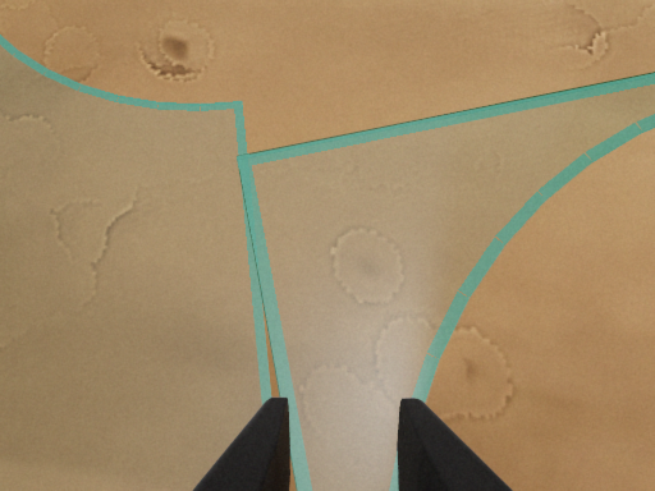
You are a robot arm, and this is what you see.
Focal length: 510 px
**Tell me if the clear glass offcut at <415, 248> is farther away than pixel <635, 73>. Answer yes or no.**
no

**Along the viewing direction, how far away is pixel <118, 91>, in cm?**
14.8

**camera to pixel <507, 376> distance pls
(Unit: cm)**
12.3

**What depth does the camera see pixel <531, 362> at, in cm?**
12.4

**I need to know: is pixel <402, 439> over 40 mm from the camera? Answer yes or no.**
yes

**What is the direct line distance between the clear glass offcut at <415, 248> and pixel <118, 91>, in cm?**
10.6

